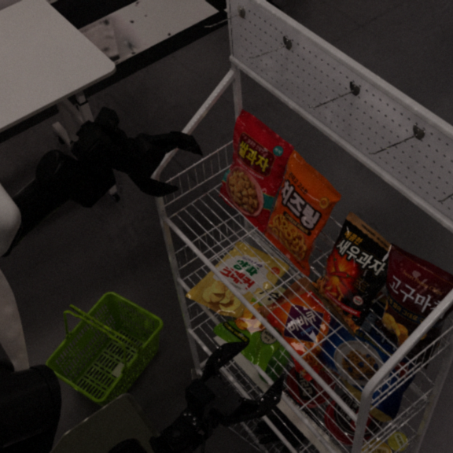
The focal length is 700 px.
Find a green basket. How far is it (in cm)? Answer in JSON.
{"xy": [153, 346], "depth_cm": 241.2}
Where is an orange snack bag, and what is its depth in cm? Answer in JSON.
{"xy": [296, 200], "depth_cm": 152.2}
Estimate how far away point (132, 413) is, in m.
2.06
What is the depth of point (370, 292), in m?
1.43
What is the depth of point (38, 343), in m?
2.56
